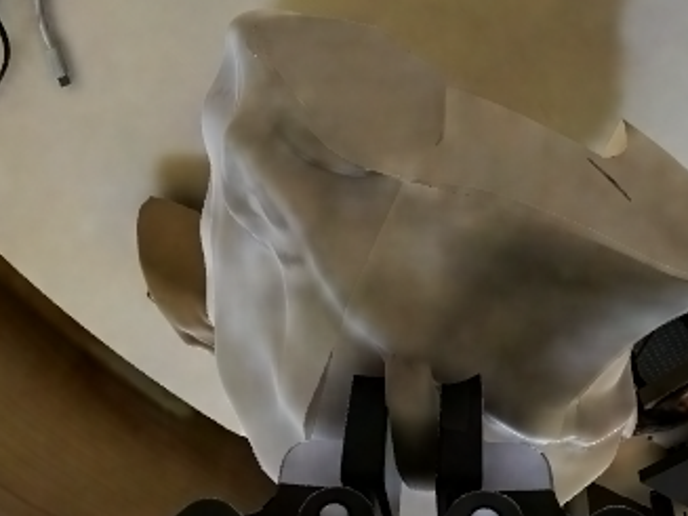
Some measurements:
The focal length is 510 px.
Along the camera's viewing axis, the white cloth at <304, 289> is 9.6 cm out.
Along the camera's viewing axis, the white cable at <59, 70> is 27.4 cm out.
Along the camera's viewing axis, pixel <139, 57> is 27.1 cm out.
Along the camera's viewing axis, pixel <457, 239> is 7.5 cm out.
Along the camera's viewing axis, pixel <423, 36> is 24.2 cm out.
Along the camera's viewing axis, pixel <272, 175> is 9.4 cm out.
